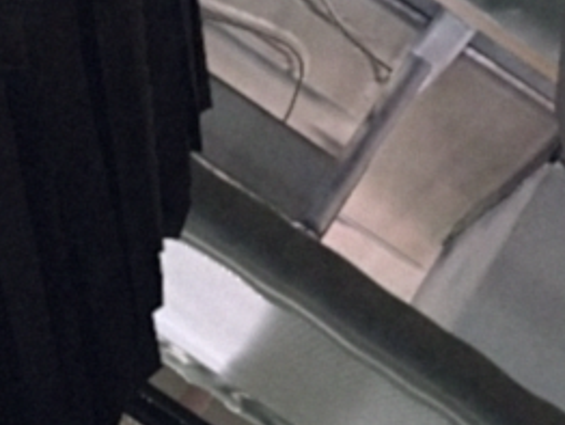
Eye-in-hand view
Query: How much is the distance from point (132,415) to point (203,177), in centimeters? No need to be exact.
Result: About 99 cm
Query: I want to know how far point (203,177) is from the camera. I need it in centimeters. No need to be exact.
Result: About 14 cm
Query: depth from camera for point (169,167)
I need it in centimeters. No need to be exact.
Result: About 7 cm
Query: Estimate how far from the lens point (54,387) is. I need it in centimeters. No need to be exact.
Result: About 5 cm
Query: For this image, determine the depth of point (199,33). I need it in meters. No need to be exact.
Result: About 0.08 m
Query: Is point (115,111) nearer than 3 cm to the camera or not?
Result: No
